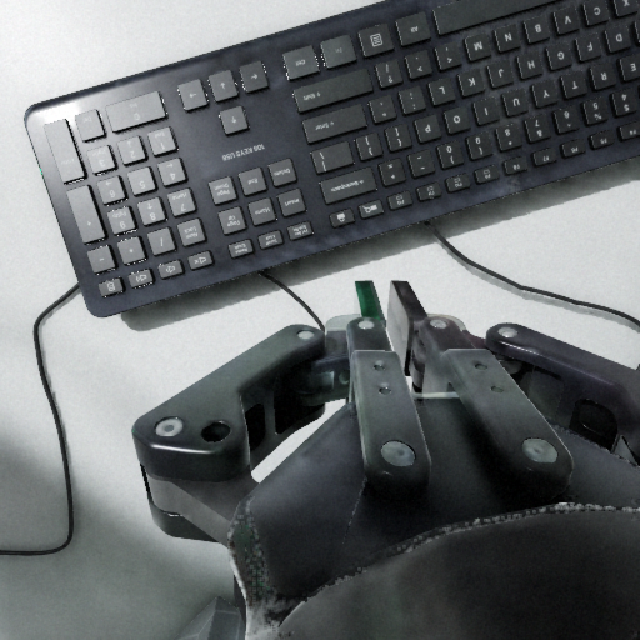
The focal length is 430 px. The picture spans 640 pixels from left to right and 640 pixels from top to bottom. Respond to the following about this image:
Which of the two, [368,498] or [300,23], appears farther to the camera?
[300,23]

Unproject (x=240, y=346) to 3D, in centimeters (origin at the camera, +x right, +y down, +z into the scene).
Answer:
(-5.6, 1.9, 30.5)

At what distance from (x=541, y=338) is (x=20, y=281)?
316 mm

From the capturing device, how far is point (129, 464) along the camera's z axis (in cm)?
31.4

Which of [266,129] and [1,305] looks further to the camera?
[1,305]

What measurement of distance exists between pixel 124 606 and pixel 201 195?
315 millimetres

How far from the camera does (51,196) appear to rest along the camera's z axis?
0.266m

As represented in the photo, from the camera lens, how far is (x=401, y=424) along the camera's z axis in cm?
8.2

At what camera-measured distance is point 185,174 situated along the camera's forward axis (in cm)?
26.6

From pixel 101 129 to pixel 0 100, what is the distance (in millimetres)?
75

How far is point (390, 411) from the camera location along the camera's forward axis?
8.5 centimetres

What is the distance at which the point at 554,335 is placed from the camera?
315mm

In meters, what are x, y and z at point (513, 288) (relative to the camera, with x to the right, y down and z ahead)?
(0.138, -0.023, 0.308)

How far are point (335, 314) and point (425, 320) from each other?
176mm

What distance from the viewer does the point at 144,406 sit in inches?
12.14

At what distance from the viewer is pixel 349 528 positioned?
0.068 metres

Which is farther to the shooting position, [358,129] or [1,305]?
[1,305]
